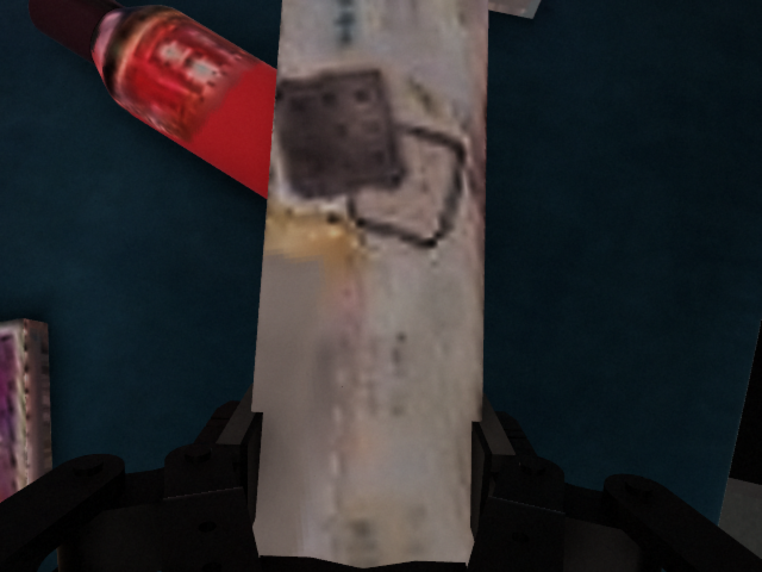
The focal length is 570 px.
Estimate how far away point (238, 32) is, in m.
0.28
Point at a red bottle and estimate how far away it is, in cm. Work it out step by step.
Location: (185, 75)
Edges: (166, 136), (226, 39)
Size in the image = sqrt((226 - 166)^2 + (136 - 39)^2) = 114 px
True size: about 4.8 cm
Distance = focal length * true size / size in the image = 570 * 4.8 / 114 = 24.0 cm
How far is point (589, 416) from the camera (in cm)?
25.0
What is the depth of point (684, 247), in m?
0.27
